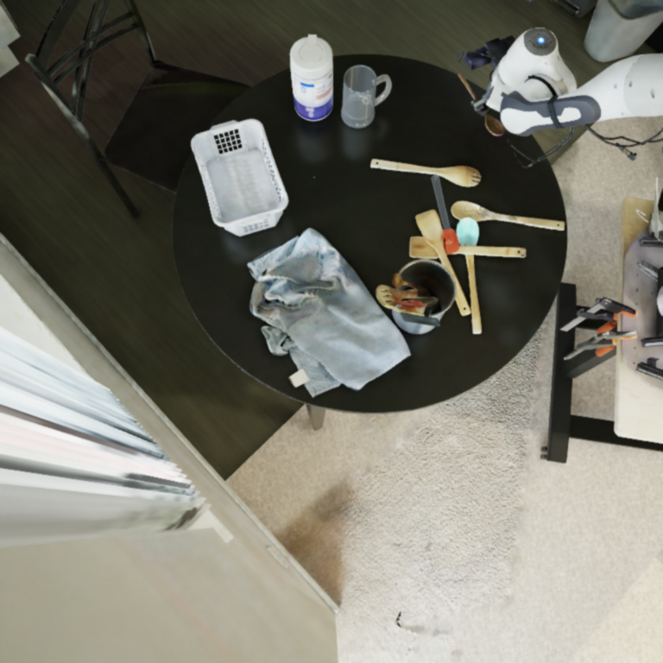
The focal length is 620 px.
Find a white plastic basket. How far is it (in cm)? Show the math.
Location: (230, 177)
Edges: (225, 122), (257, 231)
Apparent size = sqrt((257 - 225)**2 + (231 - 122)**2) = 114 px
Actual size ~ 29.0 cm
Depth = focal length * actual size / apparent size = 620 * 29.0 / 114 = 157.7 cm
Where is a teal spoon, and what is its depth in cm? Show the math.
Location: (476, 326)
Edges: (469, 254), (477, 334)
Apparent size = sqrt((477 - 469)**2 + (334 - 254)**2) = 80 px
Actual size ~ 21.3 cm
Depth = focal length * actual size / apparent size = 620 * 21.3 / 80 = 165.1 cm
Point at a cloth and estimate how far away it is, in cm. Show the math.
Location: (303, 277)
Edges: (272, 248), (364, 384)
Apparent size = sqrt((364 - 272)**2 + (384 - 248)**2) = 164 px
Actual size ~ 43.8 cm
Depth = focal length * actual size / apparent size = 620 * 43.8 / 164 = 165.6 cm
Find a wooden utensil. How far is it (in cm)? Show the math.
Location: (480, 250)
Edges: (457, 250), (525, 252)
Apparent size = sqrt((525 - 457)**2 + (252 - 250)**2) = 68 px
Actual size ~ 17.2 cm
Depth = focal length * actual size / apparent size = 620 * 17.2 / 68 = 156.8 cm
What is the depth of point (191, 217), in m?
1.669
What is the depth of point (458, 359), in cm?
155.9
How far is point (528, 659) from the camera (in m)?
2.039
